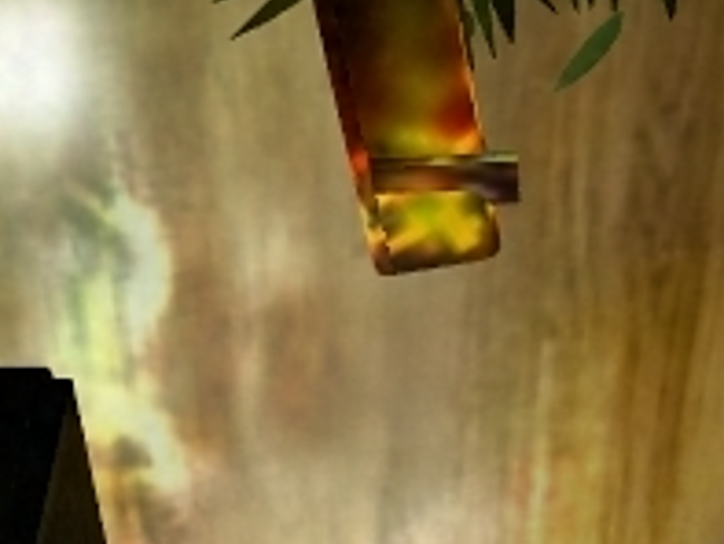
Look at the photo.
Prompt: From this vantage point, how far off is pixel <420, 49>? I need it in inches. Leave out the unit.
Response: 5.3

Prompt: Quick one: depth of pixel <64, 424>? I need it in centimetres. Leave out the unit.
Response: 11.7

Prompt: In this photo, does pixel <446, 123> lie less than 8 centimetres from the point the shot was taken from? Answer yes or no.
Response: No.

